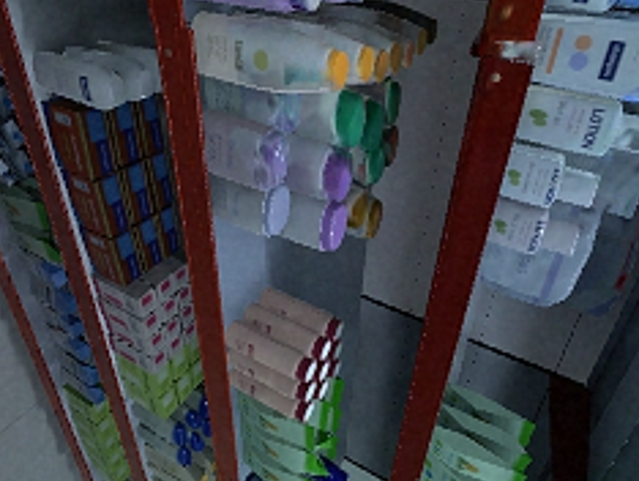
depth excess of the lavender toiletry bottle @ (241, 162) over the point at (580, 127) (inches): 4.0
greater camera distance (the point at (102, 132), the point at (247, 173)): point at (102, 132)
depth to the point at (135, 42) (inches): 30.5
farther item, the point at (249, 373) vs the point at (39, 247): point at (39, 247)
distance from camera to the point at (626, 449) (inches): 31.5
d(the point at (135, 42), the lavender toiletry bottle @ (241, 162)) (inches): 17.6
